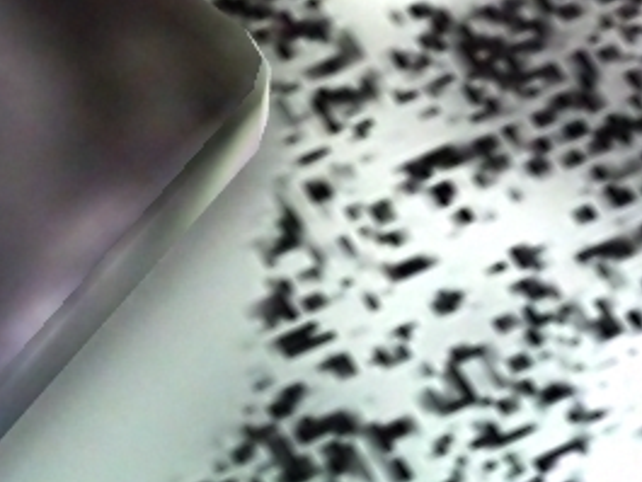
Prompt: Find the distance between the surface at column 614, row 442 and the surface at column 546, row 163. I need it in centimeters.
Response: ~6.4 cm.

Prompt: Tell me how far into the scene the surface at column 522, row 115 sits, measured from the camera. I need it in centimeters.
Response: ~105.0 cm.

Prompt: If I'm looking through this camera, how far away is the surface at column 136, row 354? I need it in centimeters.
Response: ~101.8 cm.

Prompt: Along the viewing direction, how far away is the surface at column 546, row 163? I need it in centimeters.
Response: ~104.5 cm.

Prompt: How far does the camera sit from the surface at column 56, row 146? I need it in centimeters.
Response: ~100.8 cm.

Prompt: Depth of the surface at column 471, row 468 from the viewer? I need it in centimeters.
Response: ~100.8 cm.

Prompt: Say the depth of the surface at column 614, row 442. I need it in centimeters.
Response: ~101.2 cm.

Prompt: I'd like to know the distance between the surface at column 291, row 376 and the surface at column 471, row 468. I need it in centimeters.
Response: ~4.0 cm.

